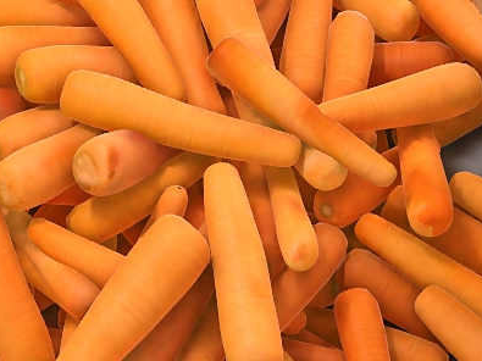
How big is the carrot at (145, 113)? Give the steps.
True span ≈ 19.1 cm
Edges: (62, 90), (298, 157)
Span in the image = √((298 − 62)² + (157 − 90)²) = 245 px
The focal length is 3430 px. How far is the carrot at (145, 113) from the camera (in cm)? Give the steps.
Depth = focal length × true span ÷ span in the image = 3430 × 19.1 ÷ 245 = 267.4 cm
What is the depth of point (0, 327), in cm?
266.0
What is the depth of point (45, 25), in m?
2.775
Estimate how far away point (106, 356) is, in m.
2.598
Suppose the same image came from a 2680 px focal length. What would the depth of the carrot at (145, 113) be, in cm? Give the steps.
Depth = focal length × true span ÷ span in the image = 2680 × 19.1 ÷ 245 = 208.9 cm
